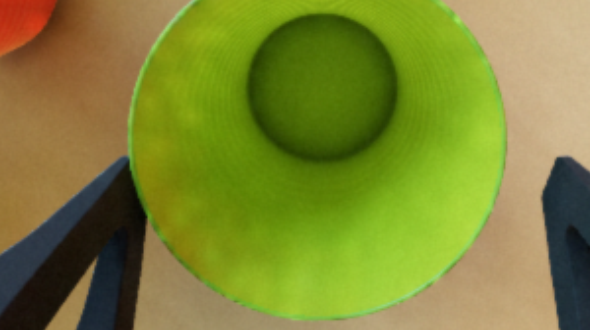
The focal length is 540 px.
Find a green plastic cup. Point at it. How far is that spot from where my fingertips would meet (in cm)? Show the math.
Where the fingertips would meet: pixel (347, 178), depth: about 11.3 cm
Green plastic cup: pixel (388, 165), depth: about 16.2 cm
Ahead = object depth - fingertip depth = 16.2 - 11.3 = 4.9 cm
Right of the fingertips: about 1.4 cm
Down from the fingertips: about 0.3 cm
Total distance = sqrt(ahead^2 + right^2 + down^2) = sqrt(4.9^2 + 1.4^2 + 0.3^2) = 5.1 cm
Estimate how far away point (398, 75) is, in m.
0.177
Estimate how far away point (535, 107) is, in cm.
18.6
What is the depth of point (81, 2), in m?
0.177
